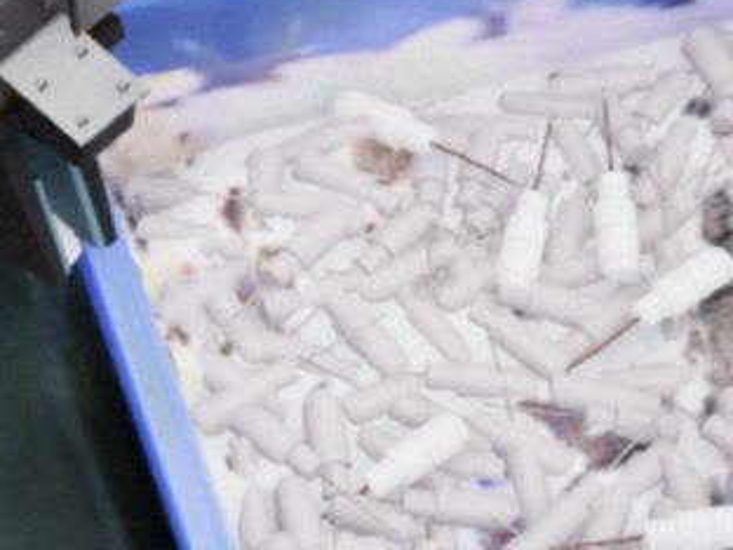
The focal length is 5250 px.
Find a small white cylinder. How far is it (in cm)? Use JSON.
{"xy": [435, 433], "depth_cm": 162.5}
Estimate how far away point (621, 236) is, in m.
1.663
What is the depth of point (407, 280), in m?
1.659
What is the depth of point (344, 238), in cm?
166.5
